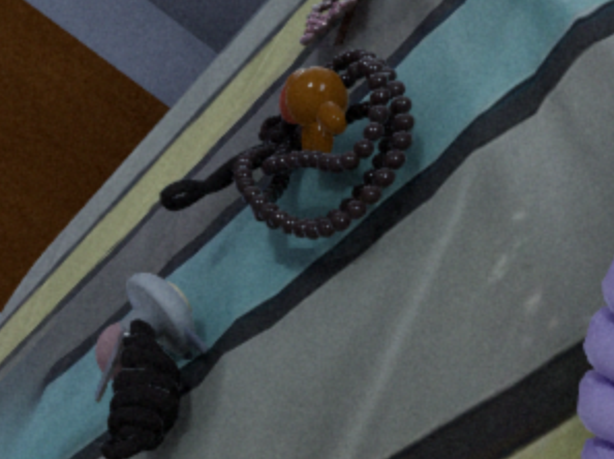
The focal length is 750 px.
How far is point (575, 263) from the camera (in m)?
0.09
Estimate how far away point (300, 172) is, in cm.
18.5
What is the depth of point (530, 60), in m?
0.13
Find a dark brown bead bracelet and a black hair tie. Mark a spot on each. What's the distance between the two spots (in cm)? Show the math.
Dark brown bead bracelet: at (300, 118), depth ≈ 15.3 cm
Black hair tie: at (133, 358), depth ≈ 15.8 cm
Gap in the image plane ≈ 6.1 cm
Depth gap = 15.8 - 15.3 = 0.5 cm
Straight-line distance = √(gap in the image plane² + depth gap²) = √(6.1² + 0.5²) = 6.1 cm
